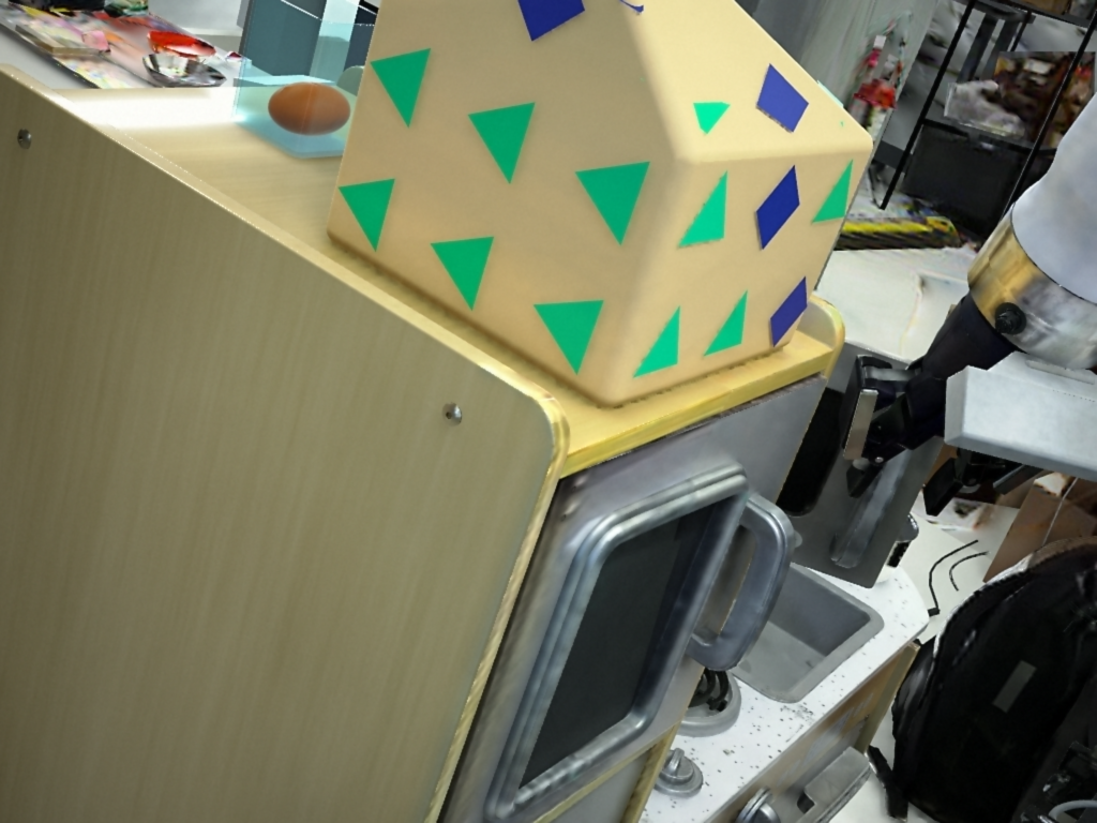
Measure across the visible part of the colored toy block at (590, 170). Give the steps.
Actual span ≈ 24.0 cm
Edge pixels: (362, 75), (822, 268)
Apparent span = √((822 − 362)² + (268 − 75)²) = 499 px
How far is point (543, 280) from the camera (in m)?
0.60
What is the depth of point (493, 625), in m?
0.58
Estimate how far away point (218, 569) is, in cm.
67.3
